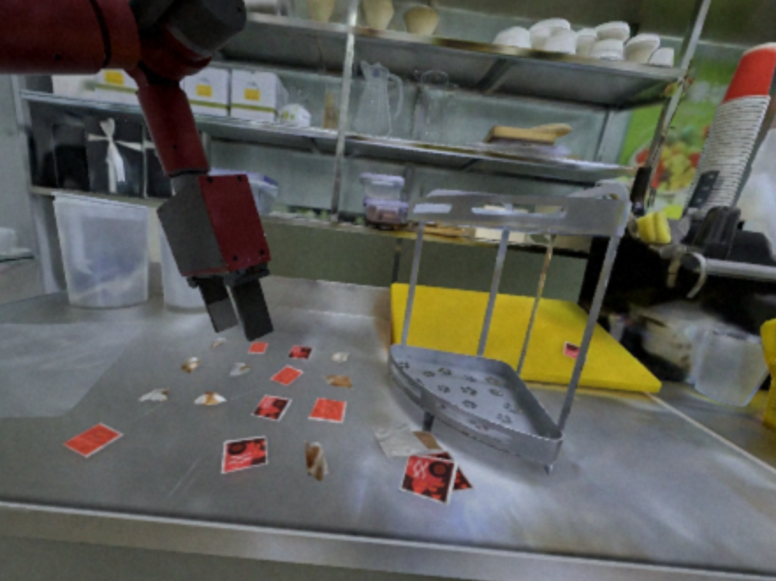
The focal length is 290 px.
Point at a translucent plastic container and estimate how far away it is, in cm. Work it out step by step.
Pixel: (94, 250)
Opposite edges: (101, 207), (101, 309)
Size in pixels = 309 - 207 = 102 px
Physical size ≈ 25.3 cm
Depth = focal length × physical size / size in pixels = 290 × 25.3 / 102 = 71.9 cm
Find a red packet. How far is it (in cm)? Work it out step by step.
Pixel: (435, 485)
Opposite edges: (405, 471), (453, 483)
Size in pixels = √((453 - 405)² + (483 - 471)²) = 49 px
Physical size ≈ 5.7 cm
Depth = focal length × physical size / size in pixels = 290 × 5.7 / 49 = 33.7 cm
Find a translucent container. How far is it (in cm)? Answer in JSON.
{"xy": [732, 381], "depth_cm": 62.6}
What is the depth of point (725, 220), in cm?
66.2
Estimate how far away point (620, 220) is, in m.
0.290
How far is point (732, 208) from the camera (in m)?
0.657
